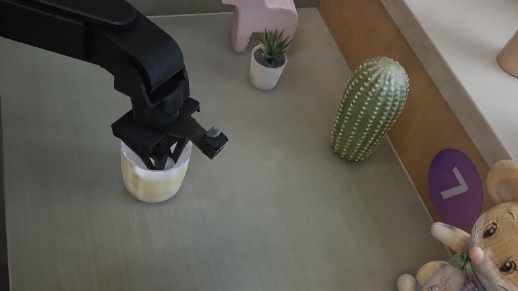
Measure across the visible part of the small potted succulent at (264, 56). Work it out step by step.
Physical size: about 6.0 cm
Opposite edges: (251, 53), (285, 63)
Apparent size = sqrt((285 - 251)^2 + (63 - 53)^2) = 35 px
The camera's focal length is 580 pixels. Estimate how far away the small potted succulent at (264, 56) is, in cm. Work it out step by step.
Depth = focal length * physical size / apparent size = 580 * 6.0 / 35 = 99.4 cm
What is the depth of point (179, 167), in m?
0.77
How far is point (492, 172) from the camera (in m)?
0.69
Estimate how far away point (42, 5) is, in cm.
64.6
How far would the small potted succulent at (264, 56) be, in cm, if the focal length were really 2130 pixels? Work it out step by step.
Depth = focal length * physical size / apparent size = 2130 * 6.0 / 35 = 365.1 cm
